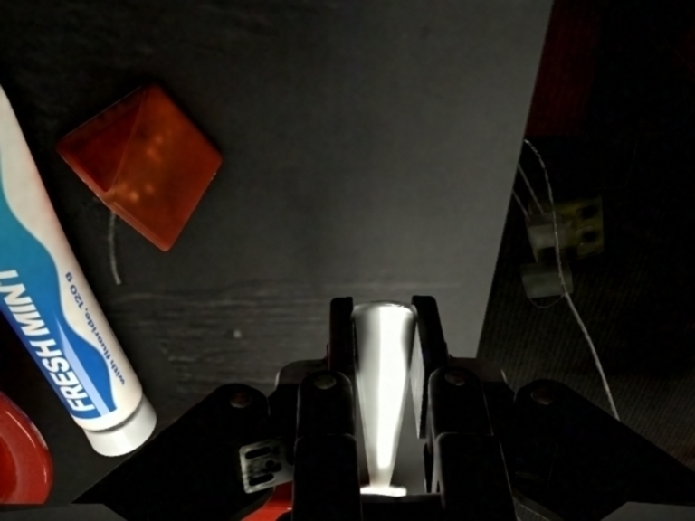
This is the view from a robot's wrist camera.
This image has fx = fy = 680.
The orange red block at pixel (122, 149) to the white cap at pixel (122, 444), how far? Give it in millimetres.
155 mm.

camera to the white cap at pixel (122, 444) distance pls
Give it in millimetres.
320 mm.

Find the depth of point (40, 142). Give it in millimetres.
251 mm.

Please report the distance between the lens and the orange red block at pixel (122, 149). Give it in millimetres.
233 mm.

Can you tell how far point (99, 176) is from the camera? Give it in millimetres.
234 mm.

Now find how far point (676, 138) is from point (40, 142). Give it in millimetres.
1078 mm.

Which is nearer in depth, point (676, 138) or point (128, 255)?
Point (128, 255).

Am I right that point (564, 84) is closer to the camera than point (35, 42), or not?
No.

